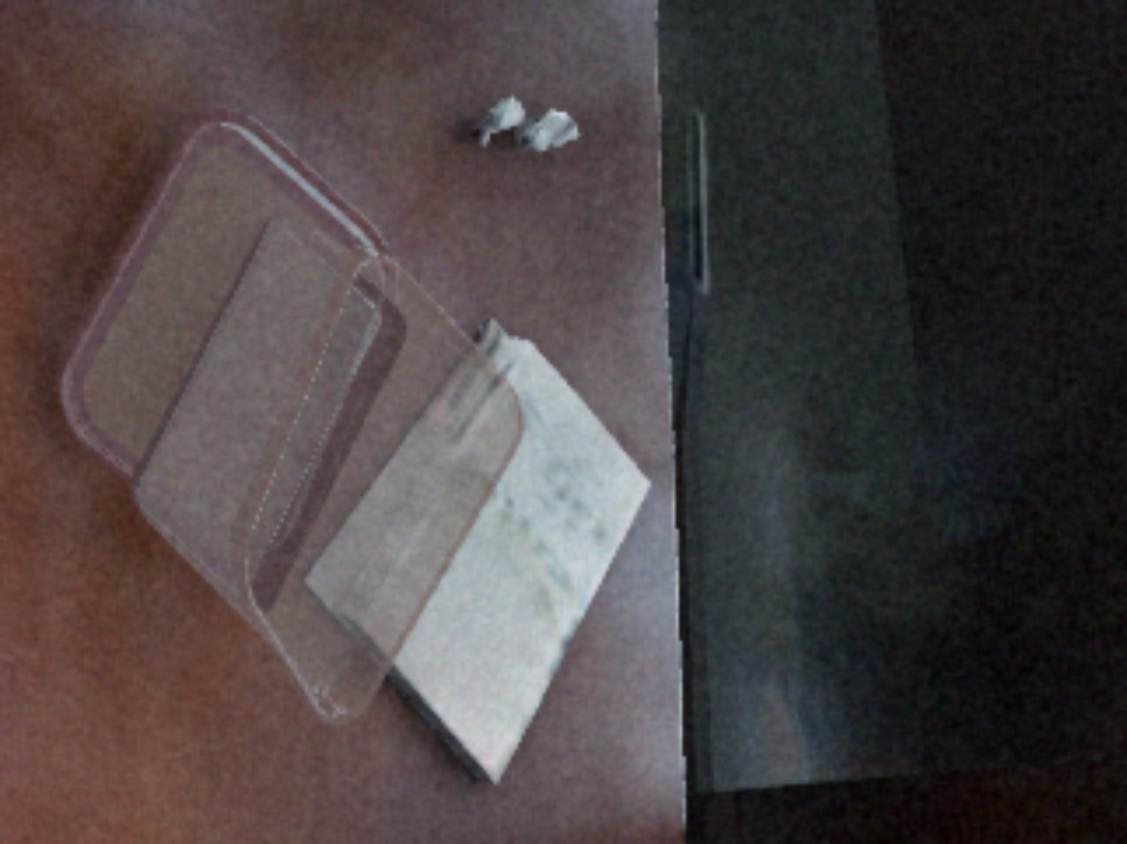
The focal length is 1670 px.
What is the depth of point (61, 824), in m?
0.557
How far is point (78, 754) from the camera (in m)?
0.569
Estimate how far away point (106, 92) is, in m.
0.675
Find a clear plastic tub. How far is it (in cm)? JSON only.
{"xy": [295, 393], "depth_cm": 61.6}
